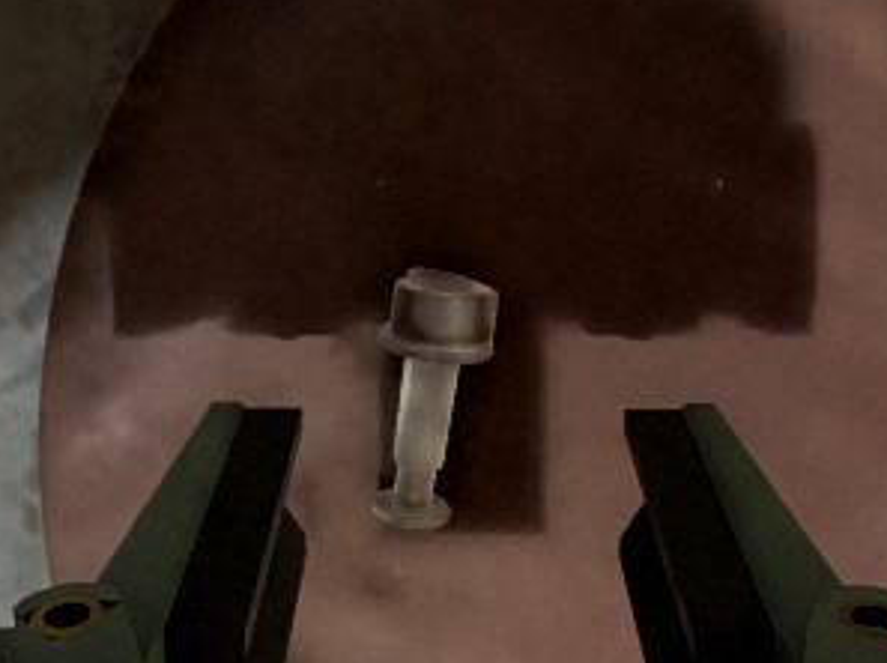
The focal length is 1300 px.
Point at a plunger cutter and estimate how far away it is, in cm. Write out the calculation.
Position in the image: (428, 309)
Edges: (388, 519), (453, 272)
Apparent size = √((453 − 388)² + (519 − 272)²) = 255 px
Actual size ≈ 4.4 cm
Distance = focal length × actual size ÷ apparent size = 1300 × 4.4 ÷ 255 = 22.4 cm
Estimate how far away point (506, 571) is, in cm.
23.5
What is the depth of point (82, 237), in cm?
23.1
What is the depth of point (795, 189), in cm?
23.1
